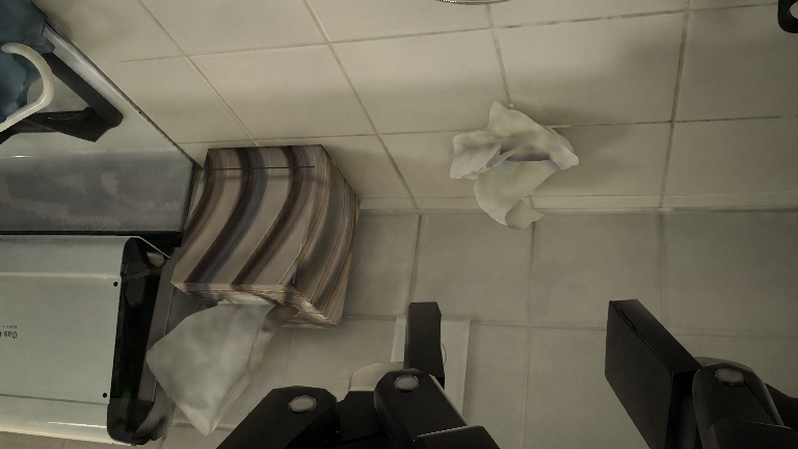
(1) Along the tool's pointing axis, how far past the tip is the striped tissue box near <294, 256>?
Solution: ~0.341 metres.
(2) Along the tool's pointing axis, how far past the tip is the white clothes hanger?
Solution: ~0.288 metres.
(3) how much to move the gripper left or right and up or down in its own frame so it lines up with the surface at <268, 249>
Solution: Left 0.135 metres, then down 0.096 metres.
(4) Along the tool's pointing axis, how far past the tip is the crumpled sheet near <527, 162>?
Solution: ~0.366 metres.
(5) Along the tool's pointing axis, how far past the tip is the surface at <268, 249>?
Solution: ~0.352 metres.
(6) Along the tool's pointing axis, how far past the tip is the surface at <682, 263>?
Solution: ~0.378 metres.
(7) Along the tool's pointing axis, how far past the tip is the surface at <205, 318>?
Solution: ~0.365 metres.
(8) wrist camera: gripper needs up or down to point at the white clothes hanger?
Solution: Up.
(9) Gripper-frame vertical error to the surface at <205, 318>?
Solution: Down 0.161 metres.
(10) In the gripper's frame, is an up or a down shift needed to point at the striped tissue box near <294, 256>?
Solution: Down.
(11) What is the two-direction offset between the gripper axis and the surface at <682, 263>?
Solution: Right 0.209 metres, then down 0.117 metres.
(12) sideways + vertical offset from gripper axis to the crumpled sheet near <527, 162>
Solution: Right 0.071 metres, then down 0.028 metres.
